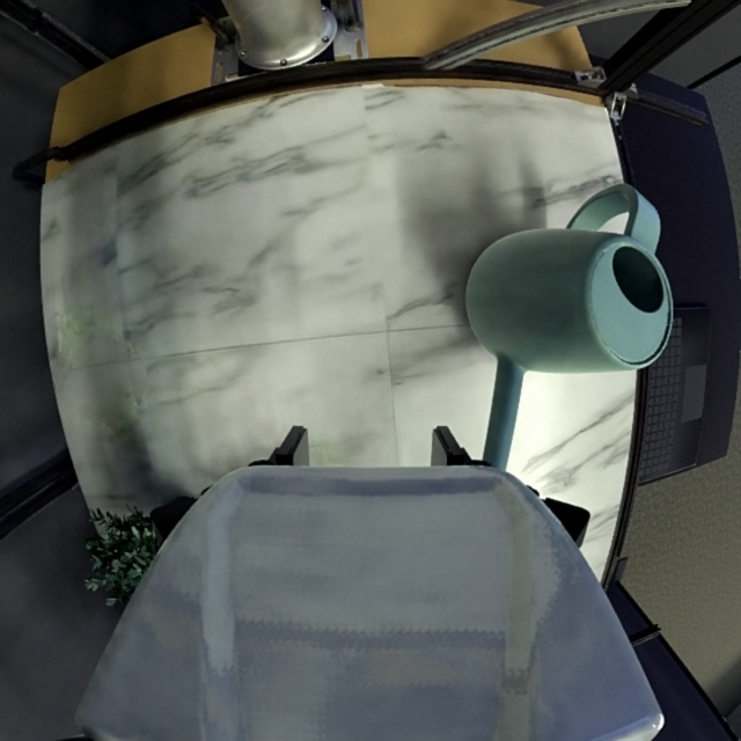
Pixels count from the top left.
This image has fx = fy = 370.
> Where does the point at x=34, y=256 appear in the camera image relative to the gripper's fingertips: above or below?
above
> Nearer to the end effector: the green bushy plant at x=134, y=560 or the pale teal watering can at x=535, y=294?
the pale teal watering can
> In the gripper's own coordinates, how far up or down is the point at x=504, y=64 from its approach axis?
361 mm up
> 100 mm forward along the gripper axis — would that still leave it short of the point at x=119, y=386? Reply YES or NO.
YES
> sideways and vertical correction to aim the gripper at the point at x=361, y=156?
9 mm left / 231 mm up
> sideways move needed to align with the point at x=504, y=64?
150 mm right
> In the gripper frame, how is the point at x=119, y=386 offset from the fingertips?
306 mm left / 11 mm down / 191 mm forward
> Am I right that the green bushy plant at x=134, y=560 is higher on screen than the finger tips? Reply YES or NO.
NO
